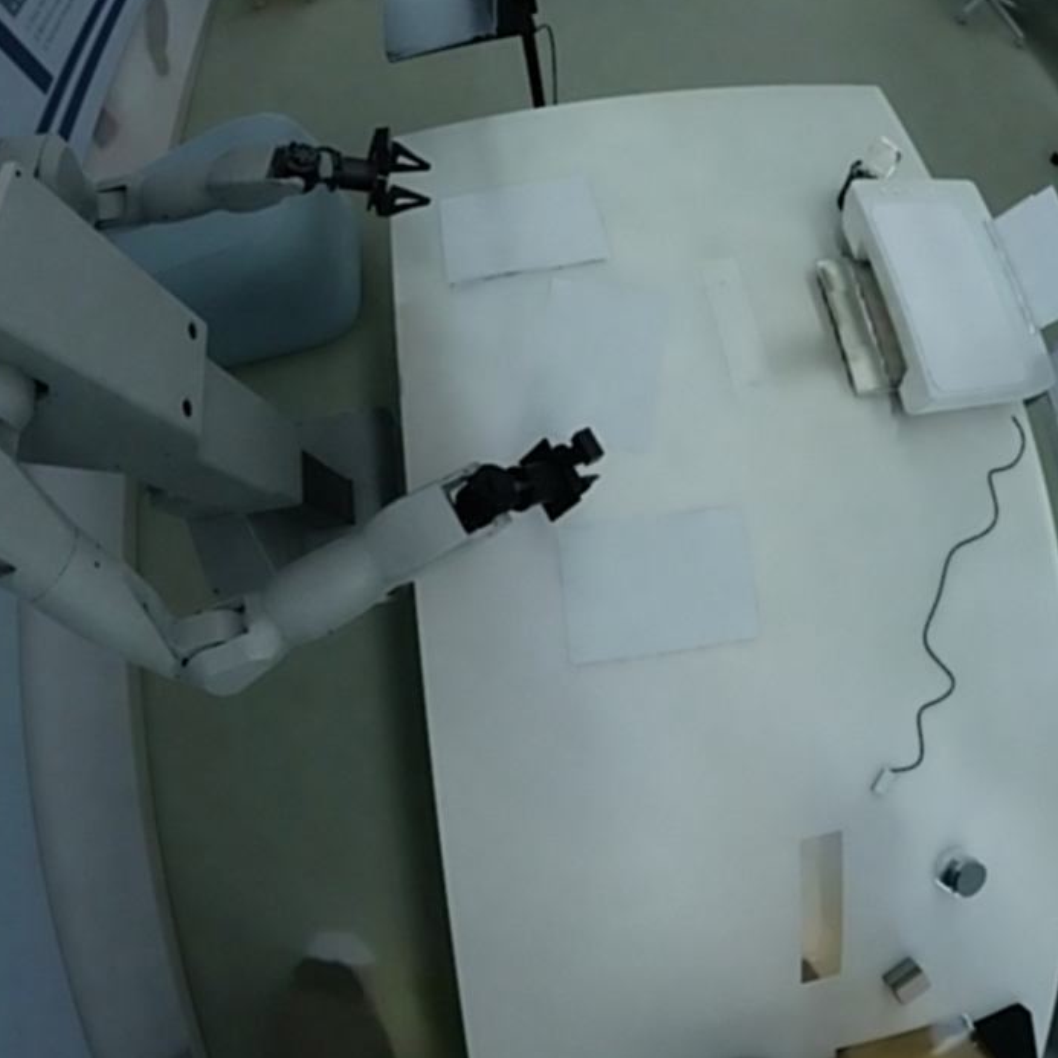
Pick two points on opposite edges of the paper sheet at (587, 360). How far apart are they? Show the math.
Real span ≈ 20.7 cm
Edge pixels: (539, 353), (657, 372)
Span in the image = sqrt((657 - 539)^2 + (372 - 353)^2) = 120 px
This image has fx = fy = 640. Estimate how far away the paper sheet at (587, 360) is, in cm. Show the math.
Depth = focal length * real span / span in the image = 640 * 20.7 / 120 = 110.4 cm
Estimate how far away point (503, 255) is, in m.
1.15
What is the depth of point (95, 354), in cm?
62.1
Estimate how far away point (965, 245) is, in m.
0.84
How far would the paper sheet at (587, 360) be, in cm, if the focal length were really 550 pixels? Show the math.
Depth = focal length * real span / span in the image = 550 * 20.7 / 120 = 94.9 cm
